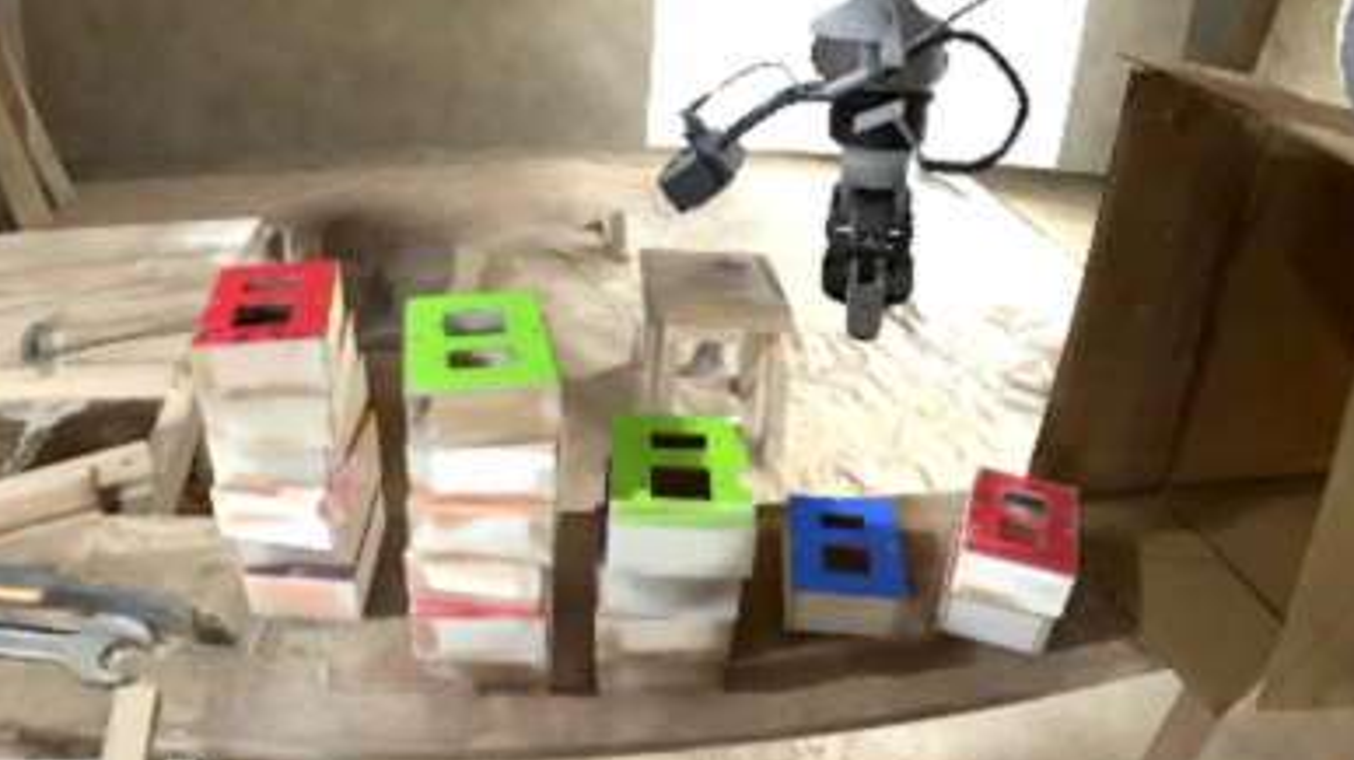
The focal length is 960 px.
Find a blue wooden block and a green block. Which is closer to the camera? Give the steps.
Blue wooden block: pixel (827, 583), depth ≈ 64.6 cm
Green block: pixel (488, 401), depth ≈ 48.4 cm
Compare the depths: 48.4 < 64.6
Answer: green block
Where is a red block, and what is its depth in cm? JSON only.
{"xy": [229, 348], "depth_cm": 49.6}
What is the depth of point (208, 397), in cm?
50.6
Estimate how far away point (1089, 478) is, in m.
0.808
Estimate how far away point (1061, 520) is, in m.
0.663
